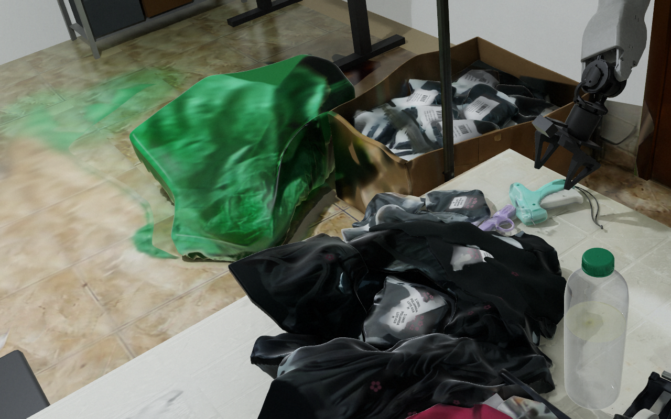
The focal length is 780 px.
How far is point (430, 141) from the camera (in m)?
2.673
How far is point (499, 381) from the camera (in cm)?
108.3
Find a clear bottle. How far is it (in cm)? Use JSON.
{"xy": [596, 327], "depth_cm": 109.0}
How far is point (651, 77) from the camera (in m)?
2.687
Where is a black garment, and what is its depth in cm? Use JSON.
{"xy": [467, 273], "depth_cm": 133.0}
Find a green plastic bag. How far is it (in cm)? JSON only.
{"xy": [216, 182], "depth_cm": 297.4}
